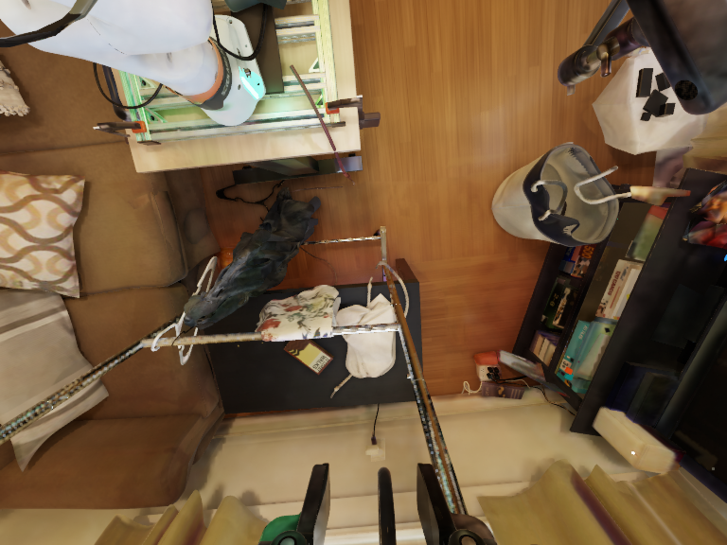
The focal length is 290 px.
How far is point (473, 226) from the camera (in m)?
1.52
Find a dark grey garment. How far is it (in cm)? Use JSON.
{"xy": [273, 244], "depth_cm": 99.5}
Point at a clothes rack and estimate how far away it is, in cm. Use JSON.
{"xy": [440, 451], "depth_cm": 36.7}
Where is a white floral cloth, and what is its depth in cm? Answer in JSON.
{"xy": [319, 312], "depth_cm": 81.6}
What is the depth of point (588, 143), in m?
1.42
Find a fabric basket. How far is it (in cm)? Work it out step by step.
Pixel: (587, 200)
Edges: (538, 239), (586, 150)
Span in pixels = sqrt((586 - 538)**2 + (239 - 150)**2) = 101 px
True span ~ 39.9 cm
Depth = focal length * true span / span in pixels = 290 * 39.9 / 101 = 114.6 cm
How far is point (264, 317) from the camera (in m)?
0.86
